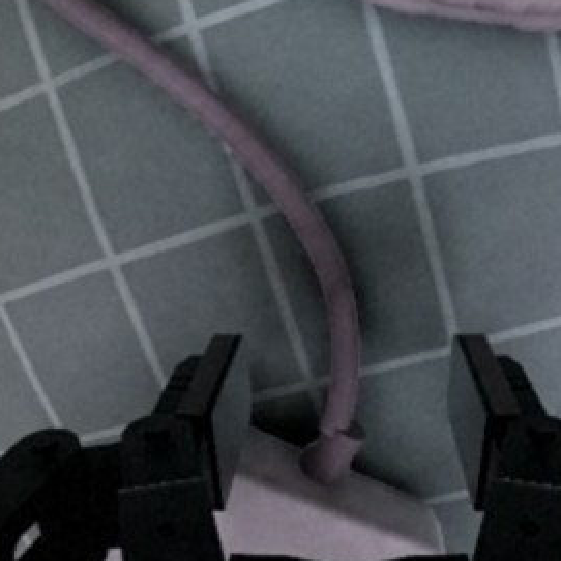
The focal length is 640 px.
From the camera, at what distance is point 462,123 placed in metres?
0.139

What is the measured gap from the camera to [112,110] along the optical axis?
14.6 cm

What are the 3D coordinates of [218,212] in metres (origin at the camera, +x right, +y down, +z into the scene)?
(-0.015, -0.016, 0.153)

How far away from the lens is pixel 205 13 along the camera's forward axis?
0.447ft

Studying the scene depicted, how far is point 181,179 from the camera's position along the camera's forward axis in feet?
0.495

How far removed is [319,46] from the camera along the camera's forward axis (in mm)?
137

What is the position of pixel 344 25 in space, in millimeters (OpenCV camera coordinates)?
(13, -57, 134)

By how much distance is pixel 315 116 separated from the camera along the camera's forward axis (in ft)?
0.467

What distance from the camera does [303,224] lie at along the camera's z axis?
14.4cm

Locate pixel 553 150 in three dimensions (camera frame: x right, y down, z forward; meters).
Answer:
(0.064, -0.031, 0.138)

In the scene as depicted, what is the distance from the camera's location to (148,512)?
2.99 inches

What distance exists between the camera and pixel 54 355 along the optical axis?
17.2cm
